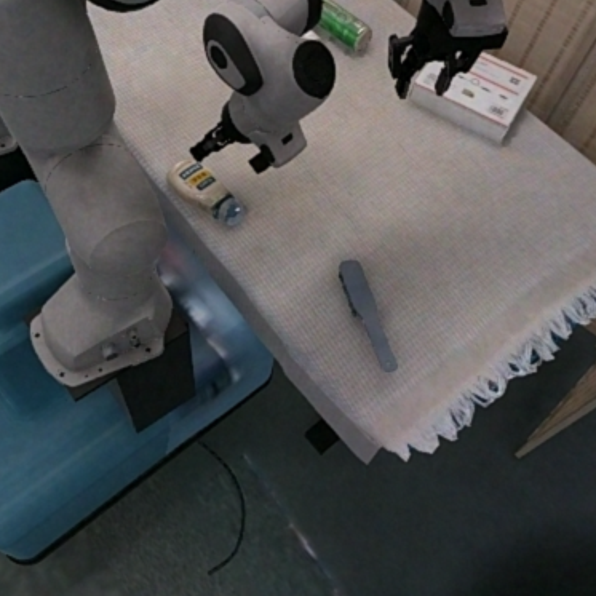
<question>The green can located at 360,31 or the grey brush located at 360,288: which one is nearer the camera?</question>
<answer>the grey brush</answer>
<question>Estimate how far the green can located at 360,31 lies from pixel 254,24 in the physical scene. I need it in cm.</question>
<answer>59.7 cm</answer>
<question>Which is the far one, pixel 457,15 or the cream mayonnaise bottle located at 202,190?</question>
<answer>the cream mayonnaise bottle located at 202,190</answer>
<question>Judging from the image, how far is the cream mayonnaise bottle located at 202,190 from the grey brush located at 360,288? I need it in cm.</question>
<answer>31.9 cm</answer>
<question>how far past pixel 55,198 is pixel 350,290, depth-wise
I need it in cm.</question>
<answer>36.4 cm</answer>
<question>Report the depth value at pixel 254,24. I need it in cm.</question>
<answer>80.3 cm</answer>
<question>Find the depth of pixel 162,414. I need it in cm.</question>
<answer>129.6 cm</answer>
